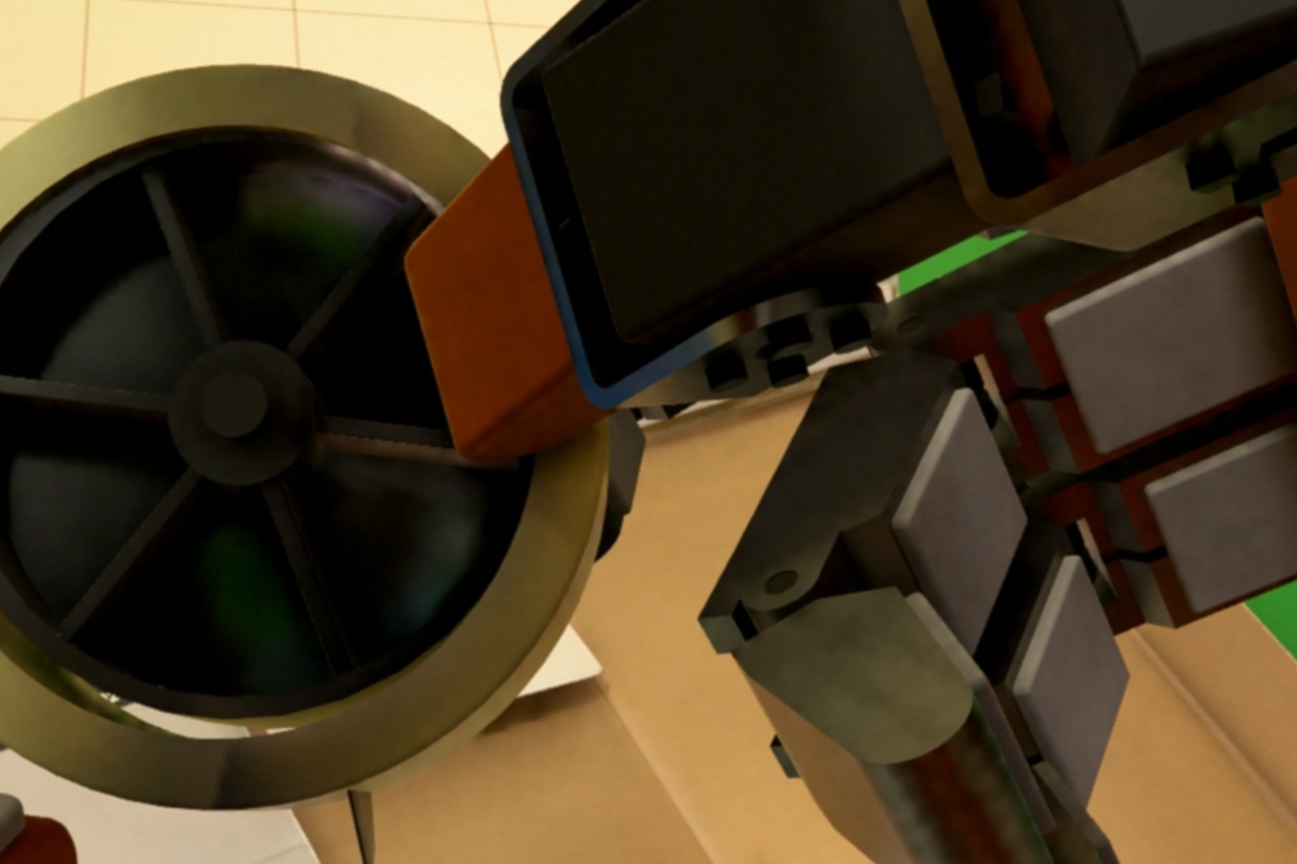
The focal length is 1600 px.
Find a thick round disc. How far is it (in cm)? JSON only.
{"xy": [151, 289], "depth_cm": 20.6}
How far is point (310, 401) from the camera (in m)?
0.193
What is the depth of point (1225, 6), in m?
0.108
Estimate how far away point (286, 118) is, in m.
0.196
